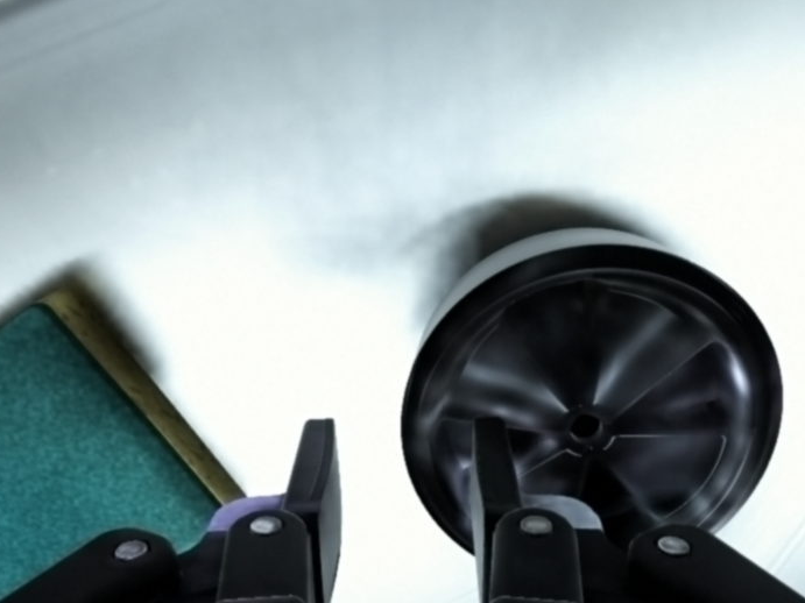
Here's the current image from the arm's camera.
Question: Tell me whether the jaws would still fall short of the spot at (669, 98) once pushed 0.8 inches along their axis. True or false?
Answer: True

Question: What's the lateral misalignment of the spot at (669, 98) relative to the jaws? Tell me briefly.
Answer: It comes to 2.4 inches to the right.

Question: Does the end effector need a leftward or rightward shift to align with the spot at (213, 327)? Tell me briefly.
Answer: Left, I think.

Question: How much further along its pointing direction must the tool tip go to reach the level of the spot at (213, 327)? Tell me briefly.
Answer: 1.9 inches in the pointing direction.

